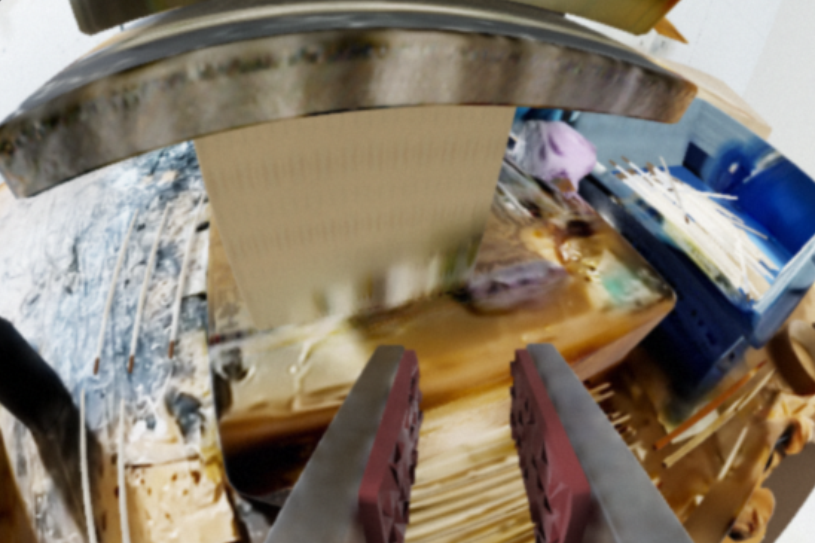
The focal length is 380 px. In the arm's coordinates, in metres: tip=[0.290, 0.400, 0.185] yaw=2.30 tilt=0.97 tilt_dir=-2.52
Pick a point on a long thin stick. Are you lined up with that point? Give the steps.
Long thin stick: at (121, 502)
Going straight down, the gripper lands at: (421, 510)
Offset right in the image ≈ -0.178 m
Offset up in the image ≈ -0.028 m, ignoring height (the point only appears above the landing spot because of the viewpoint)
Image right, in the arm's axes = (cos(yaw), sin(yaw)) = (cos(2.30), sin(2.30)) = (-0.666, 0.746)
Image up, in the arm's axes = (-sin(yaw), cos(yaw)) = (-0.746, -0.666)
Move = offset right × image right + offset up × image up = -0.178 × (-0.666, 0.746) + (-0.028) × (-0.746, -0.666) = (0.139, -0.114) m
Goal = tip + move = (0.290, 0.400) + (0.139, -0.114) = (0.429, 0.286) m
Length of the move = √(0.139² + (-0.114)²) = 0.180 m
Lined up (within 0.02 m)? 0.180 ≥ 0.02, so no
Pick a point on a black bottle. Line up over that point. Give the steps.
Black bottle: at (37, 383)
Going straight down, the gripper lands at: (421, 510)
Offset right in the image ≈ -0.267 m
Offset up in the image ≈ 0.020 m
Image right, in the arm's axes = (cos(yaw), sin(yaw)) = (cos(2.30), sin(2.30)) = (-0.666, 0.746)
Image up, in the arm's axes = (-sin(yaw), cos(yaw)) = (-0.746, -0.666)
Move = offset right × image right + offset up × image up = -0.267 × (-0.666, 0.746) + 0.020 × (-0.746, -0.666) = (0.163, -0.213) m
Goal = tip + move = (0.290, 0.400) + (0.163, -0.213) = (0.453, 0.187) m
Length of the move = √(0.163² + (-0.213)²) = 0.268 m
Lined up before moving (within 0.02 m)? 0.268 ≥ 0.02, so no
